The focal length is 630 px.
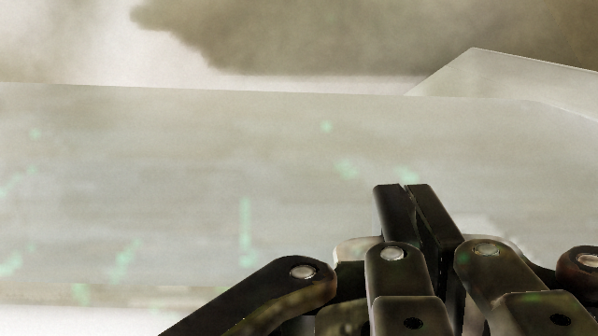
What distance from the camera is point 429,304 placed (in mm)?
98

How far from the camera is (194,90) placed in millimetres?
542

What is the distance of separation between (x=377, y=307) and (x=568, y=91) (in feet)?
1.678

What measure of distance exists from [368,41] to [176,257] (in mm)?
800

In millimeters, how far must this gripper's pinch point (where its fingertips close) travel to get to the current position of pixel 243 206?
72

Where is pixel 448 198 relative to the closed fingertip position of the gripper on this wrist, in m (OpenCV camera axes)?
(0.031, -0.002, 0.074)

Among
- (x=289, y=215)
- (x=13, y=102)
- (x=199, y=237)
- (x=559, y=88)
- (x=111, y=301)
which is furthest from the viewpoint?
(x=559, y=88)

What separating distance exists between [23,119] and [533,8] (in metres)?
0.781

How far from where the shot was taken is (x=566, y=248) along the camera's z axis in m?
0.192

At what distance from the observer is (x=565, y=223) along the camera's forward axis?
217mm

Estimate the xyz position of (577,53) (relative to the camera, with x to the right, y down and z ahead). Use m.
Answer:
(0.419, -0.172, 0.945)

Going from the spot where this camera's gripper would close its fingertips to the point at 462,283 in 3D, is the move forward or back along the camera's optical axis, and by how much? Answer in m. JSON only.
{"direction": "back", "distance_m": 0.046}

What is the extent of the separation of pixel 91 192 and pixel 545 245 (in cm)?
15.9

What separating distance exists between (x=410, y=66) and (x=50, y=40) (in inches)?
21.06

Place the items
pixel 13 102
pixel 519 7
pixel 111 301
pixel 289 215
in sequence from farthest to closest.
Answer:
pixel 519 7 > pixel 13 102 > pixel 289 215 > pixel 111 301

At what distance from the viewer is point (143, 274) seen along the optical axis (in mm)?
163

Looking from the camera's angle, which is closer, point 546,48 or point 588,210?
point 588,210

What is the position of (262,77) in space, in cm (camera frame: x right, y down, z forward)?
(-5.5, -13.6, 94.4)

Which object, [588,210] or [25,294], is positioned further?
[588,210]

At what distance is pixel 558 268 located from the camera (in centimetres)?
11.9

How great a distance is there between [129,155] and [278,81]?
66.5 centimetres

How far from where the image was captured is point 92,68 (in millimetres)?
936

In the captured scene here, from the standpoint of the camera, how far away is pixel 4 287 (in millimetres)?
148

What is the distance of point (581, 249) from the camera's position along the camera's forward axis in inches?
4.77

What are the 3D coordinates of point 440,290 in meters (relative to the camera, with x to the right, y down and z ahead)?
(0.030, 0.026, 0.134)

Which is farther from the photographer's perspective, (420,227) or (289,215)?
(289,215)

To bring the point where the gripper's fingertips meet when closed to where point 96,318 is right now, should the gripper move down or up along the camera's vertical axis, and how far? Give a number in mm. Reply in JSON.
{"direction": "down", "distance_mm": 20}
